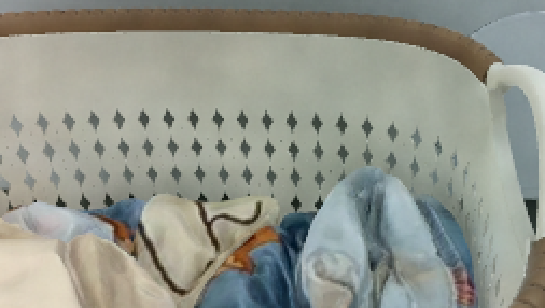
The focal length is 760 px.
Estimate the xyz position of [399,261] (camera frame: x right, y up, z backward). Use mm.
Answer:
(54, -45, -314)

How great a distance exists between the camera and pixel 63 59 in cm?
37.7

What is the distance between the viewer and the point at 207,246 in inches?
14.02

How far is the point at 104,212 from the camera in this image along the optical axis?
38.0 cm

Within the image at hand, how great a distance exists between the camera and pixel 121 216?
381 millimetres

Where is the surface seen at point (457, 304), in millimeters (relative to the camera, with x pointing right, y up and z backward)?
(73, -59, -289)

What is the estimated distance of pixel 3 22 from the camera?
371mm

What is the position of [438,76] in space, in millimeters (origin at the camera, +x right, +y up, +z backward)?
(74, 35, -336)

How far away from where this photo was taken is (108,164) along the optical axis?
0.404 meters

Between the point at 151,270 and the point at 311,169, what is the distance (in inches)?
3.78

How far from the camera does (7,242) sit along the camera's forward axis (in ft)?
1.011

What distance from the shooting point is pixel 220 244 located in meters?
0.356

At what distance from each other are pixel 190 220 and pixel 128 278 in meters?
0.082

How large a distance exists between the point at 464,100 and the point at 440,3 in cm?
6.9

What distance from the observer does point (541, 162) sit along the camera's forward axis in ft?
0.726

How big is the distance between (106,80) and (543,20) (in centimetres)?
21.6
